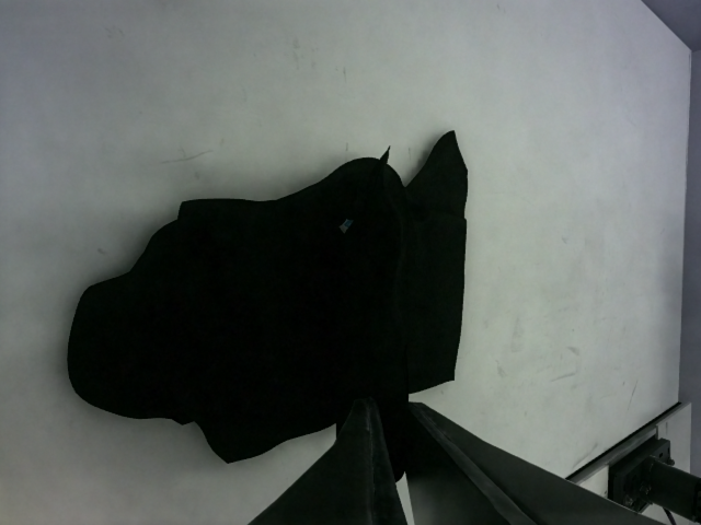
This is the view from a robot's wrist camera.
What depth would a depth sensor at the camera report for pixel 227,323? A rough figure will do.
Answer: It's roughly 20 centimeters from the lens.
Is the camera closer to pixel 208,459 than to pixel 571,234? Write 1 for yes and 0 for no.
Answer: 1
Estimate the depth separation of pixel 581,447 relative to pixel 172,185. A rough figure will do.
Answer: It's 28 centimeters deeper.
How far is pixel 390,407 from where the picture was taken? A rough figure will do.
Answer: About 9 centimeters from the camera.
Estimate depth: pixel 690,47. A rough figure will do.
Answer: The depth is 72 centimeters.
